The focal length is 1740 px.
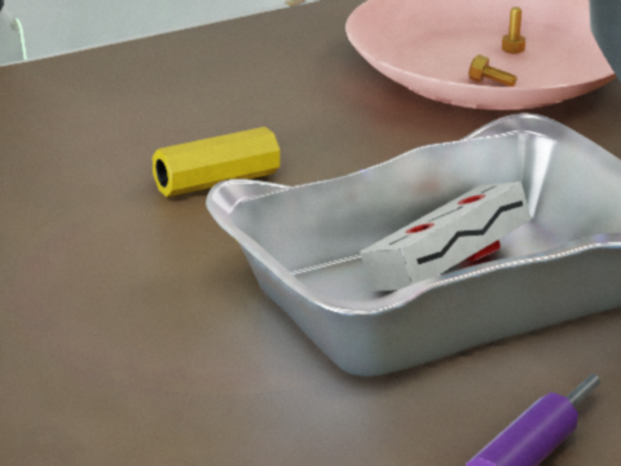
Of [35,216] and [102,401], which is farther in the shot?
[35,216]

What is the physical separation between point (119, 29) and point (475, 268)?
3.808ft

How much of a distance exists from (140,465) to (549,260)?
0.726 feet

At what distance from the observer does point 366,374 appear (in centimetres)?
82.5

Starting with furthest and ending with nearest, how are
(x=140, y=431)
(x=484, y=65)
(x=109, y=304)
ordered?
(x=484, y=65)
(x=109, y=304)
(x=140, y=431)

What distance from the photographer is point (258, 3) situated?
2011mm

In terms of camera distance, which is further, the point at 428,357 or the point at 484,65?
the point at 484,65

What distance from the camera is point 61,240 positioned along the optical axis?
95.1cm

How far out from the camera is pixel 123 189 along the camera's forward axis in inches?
39.67

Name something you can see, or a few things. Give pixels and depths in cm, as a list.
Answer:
- silver foil tray (568, 184): 95.5 cm
- punch (528, 436): 75.3 cm
- yellow octagonal tube (259, 154): 100.7 cm
- brass fastener (512, 42): 118.6 cm

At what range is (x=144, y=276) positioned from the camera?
0.917m

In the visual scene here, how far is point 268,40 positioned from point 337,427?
1.585 feet

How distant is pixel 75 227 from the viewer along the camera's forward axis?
965mm

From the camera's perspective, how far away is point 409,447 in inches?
30.73

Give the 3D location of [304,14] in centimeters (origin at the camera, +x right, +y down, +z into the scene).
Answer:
(-0.4, -15.9, 126.6)

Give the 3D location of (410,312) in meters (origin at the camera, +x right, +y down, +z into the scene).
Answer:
(0.047, 0.037, 0.813)

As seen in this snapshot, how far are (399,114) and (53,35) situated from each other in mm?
848

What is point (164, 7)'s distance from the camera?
1942 mm
